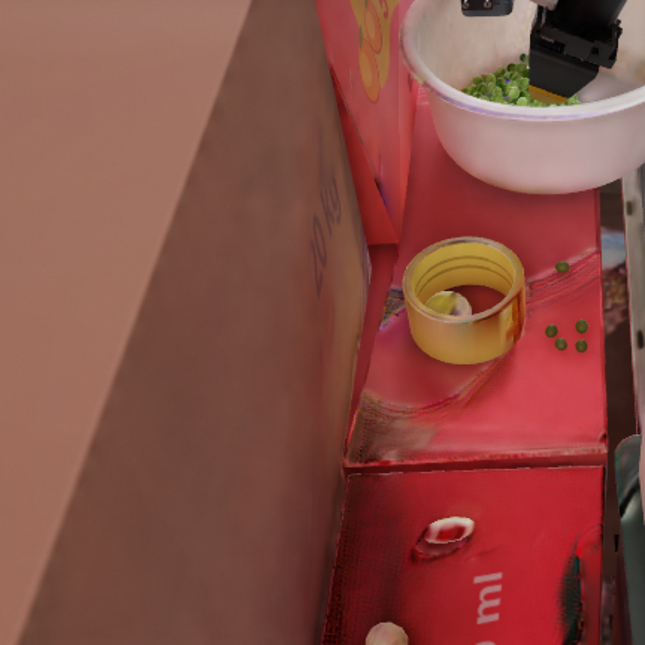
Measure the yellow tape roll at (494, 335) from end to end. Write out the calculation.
Physical size ≈ 10.0 cm
Edge pixels: (461, 237), (468, 364)
Size in the image = √((468 - 461)² + (364 - 237)²) = 127 px
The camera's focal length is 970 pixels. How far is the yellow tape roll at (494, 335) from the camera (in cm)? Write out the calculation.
Distance = focal length × physical size / size in the image = 970 × 10.0 / 127 = 76.4 cm
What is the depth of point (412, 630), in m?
0.596
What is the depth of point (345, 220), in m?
0.715
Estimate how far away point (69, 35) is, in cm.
50.0
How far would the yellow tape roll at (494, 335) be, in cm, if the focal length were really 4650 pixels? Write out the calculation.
Distance = focal length × physical size / size in the image = 4650 × 10.0 / 127 = 366.1 cm
